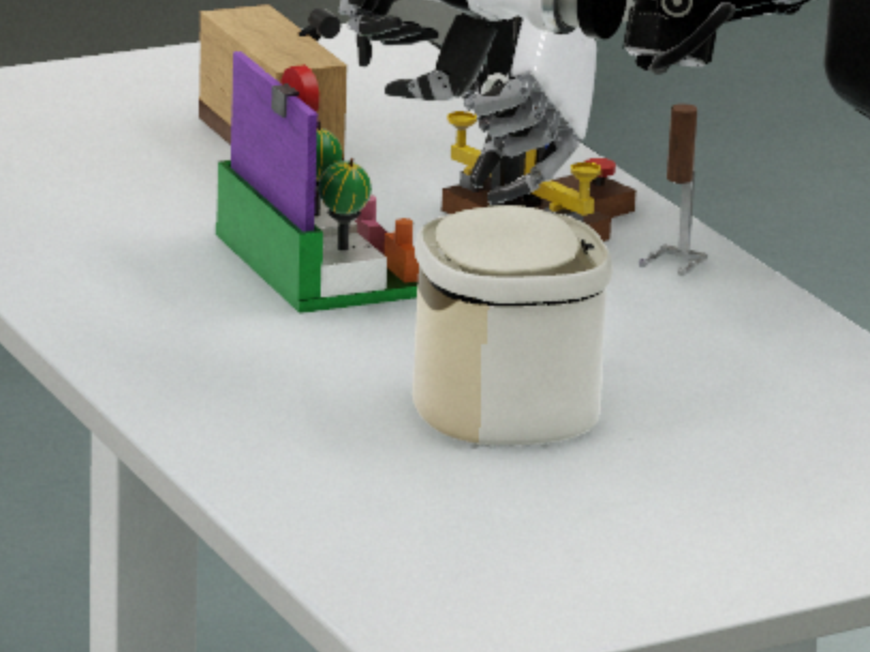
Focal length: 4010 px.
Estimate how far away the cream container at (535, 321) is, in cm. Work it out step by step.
True size ≈ 17.7 cm
Edges: (510, 444), (514, 205)
Apparent size = √((514 - 510)² + (444 - 205)²) = 239 px
Depth = focal length · true size / apparent size = 4010 · 17.7 / 239 = 297.0 cm
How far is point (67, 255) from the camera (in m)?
3.08
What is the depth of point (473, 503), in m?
2.70
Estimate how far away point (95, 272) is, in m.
3.05
